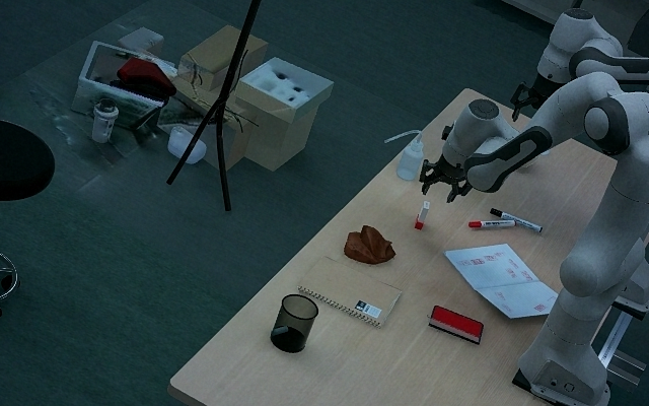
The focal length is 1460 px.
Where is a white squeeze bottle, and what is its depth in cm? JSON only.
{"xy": [413, 158], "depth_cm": 388.1}
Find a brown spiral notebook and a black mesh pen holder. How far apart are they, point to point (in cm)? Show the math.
Brown spiral notebook: at (355, 295), depth: about 341.6 cm
Black mesh pen holder: at (296, 331), depth: about 315.2 cm
Difference in the image plane: about 14.5 cm
Depth difference = 341.6 - 315.2 = 26.4 cm
Total distance = sqrt(difference in the image plane^2 + depth difference^2) = sqrt(14.5^2 + 26.4^2) = 30.1 cm
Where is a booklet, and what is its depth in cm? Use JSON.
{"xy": [508, 296], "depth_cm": 358.5}
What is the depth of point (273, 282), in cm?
337.6
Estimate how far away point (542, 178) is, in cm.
415.4
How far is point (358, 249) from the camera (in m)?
3.532
